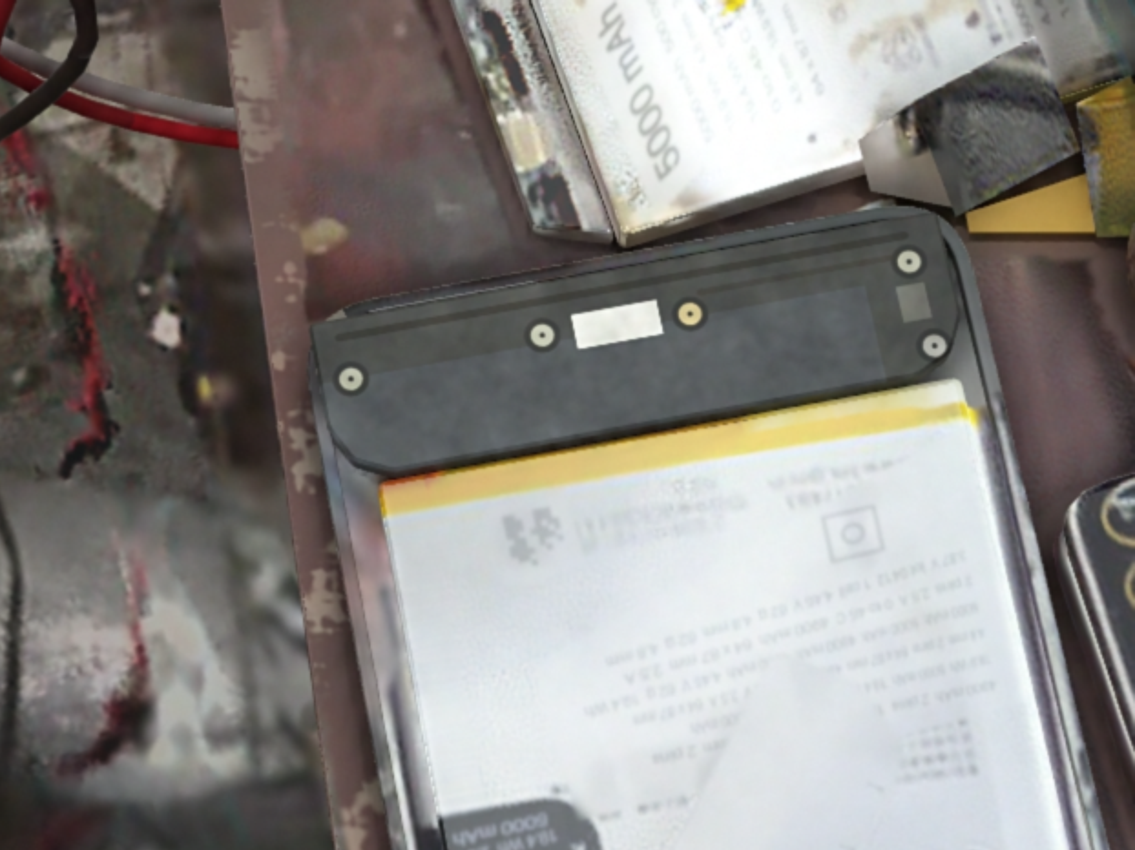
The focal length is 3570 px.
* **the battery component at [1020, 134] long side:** 2.3 centimetres
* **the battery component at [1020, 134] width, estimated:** 1.4 centimetres
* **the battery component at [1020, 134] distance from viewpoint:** 39.1 centimetres
